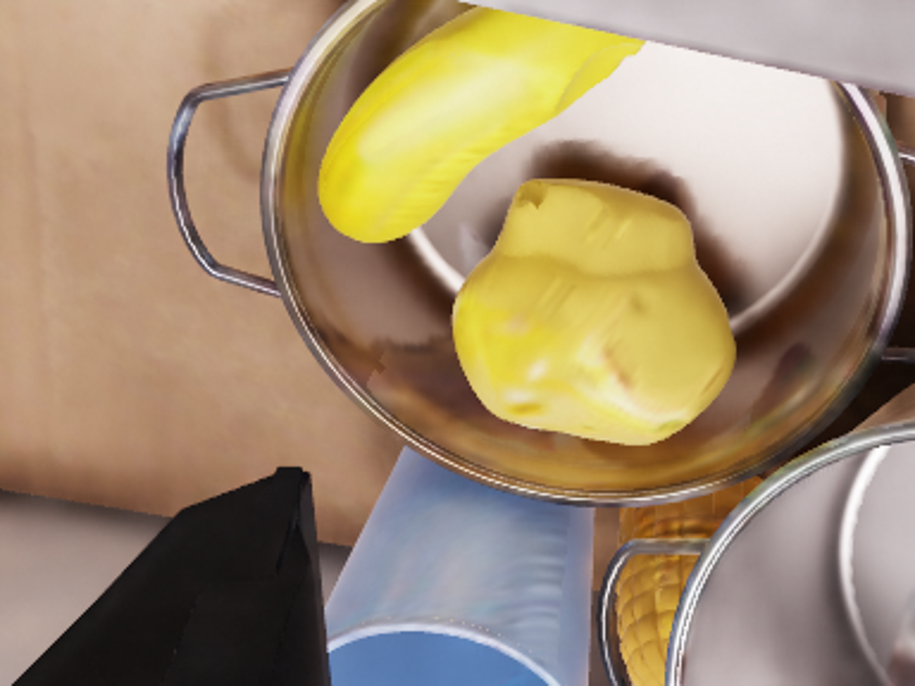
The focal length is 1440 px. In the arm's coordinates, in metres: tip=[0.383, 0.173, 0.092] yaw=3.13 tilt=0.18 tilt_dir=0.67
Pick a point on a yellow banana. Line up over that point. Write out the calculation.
Yellow banana: at (401, 153)
Where the gripper would land: (751, 62)
Offset right in the picture ≈ -0.047 m
Offset up in the picture ≈ -0.006 m
Picture right, in the arm's axes = (cos(yaw), sin(yaw)) = (cos(3.13), sin(3.13)) = (-1.000, 0.012)
Picture up, in the arm's axes = (-sin(yaw), cos(yaw)) = (-0.012, -1.000)
Move = offset right × picture right + offset up × picture up = -0.047 × (-1.000, 0.012) + (-0.006) × (-0.012, -1.000) = (0.047, 0.005) m
New position = tip + move = (0.383, 0.173) + (0.047, 0.005) = (0.430, 0.178) m
Length of the move = √(0.047² + 0.005²) = 0.047 m
Lined up to begin with (within 0.02 m)? 0.047 ≥ 0.02, so no
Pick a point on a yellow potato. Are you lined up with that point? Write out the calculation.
Yellow potato: at (625, 334)
Where the gripper would land: (751, 62)
Offset right in the picture ≈ -0.016 m
Offset up in the picture ≈ -0.034 m
Picture right, in the arm's axes = (cos(yaw), sin(yaw)) = (cos(3.13), sin(3.13)) = (-1.000, 0.012)
Picture up, in the arm's axes = (-sin(yaw), cos(yaw)) = (-0.012, -1.000)
Move = offset right × picture right + offset up × picture up = -0.016 × (-1.000, 0.012) + (-0.034) × (-0.012, -1.000) = (0.016, 0.034) m
New position = tip + move = (0.383, 0.173) + (0.016, 0.034) = (0.399, 0.207) m
Length of the move = √(0.016² + 0.034²) = 0.038 m
Lined up (within 0.02 m)? 0.038 ≥ 0.02, so no
